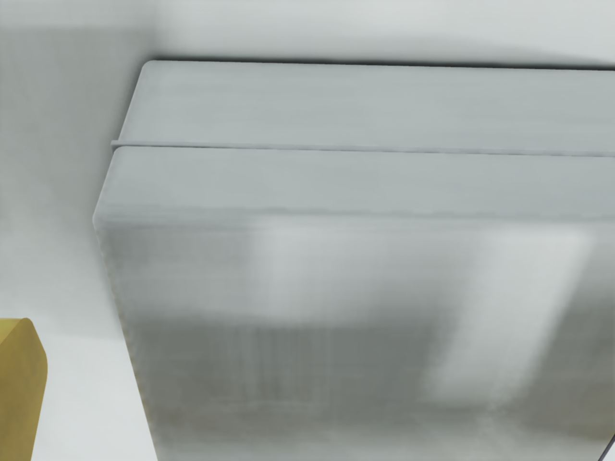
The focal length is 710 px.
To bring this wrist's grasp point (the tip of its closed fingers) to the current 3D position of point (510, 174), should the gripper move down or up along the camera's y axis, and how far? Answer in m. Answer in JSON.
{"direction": "up", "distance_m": 0.024}

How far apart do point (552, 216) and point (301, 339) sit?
0.115 ft

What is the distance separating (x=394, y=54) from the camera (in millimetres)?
103

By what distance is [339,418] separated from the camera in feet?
0.352

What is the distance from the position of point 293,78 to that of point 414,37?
18 mm

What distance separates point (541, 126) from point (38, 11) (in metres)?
0.070

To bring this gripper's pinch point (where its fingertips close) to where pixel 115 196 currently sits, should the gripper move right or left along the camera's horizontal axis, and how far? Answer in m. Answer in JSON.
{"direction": "left", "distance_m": 0.027}

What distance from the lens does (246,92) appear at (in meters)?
0.097

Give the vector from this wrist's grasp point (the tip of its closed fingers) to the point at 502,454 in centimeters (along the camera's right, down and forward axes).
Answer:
(2.6, 1.9, 0.3)

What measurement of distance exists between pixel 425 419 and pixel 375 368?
16mm

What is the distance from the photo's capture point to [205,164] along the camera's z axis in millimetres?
86

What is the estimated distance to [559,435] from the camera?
0.360 ft

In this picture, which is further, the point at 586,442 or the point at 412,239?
the point at 586,442

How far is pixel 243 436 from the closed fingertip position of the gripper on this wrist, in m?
0.021

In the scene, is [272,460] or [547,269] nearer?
[547,269]

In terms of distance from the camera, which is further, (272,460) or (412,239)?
(272,460)

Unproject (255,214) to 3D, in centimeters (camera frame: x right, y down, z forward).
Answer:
(-0.6, -0.2, 8.0)

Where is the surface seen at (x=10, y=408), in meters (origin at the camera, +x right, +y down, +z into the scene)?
(-0.043, 0.026, 0.103)

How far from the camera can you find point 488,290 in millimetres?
86

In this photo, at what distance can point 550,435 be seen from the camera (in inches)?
4.32

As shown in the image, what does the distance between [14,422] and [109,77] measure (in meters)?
0.053

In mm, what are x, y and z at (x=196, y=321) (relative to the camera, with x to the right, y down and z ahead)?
(-14, 12, 91)

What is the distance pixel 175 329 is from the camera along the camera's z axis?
9.3 cm

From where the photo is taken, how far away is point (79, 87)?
0.352 ft

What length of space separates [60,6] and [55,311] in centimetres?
6.9
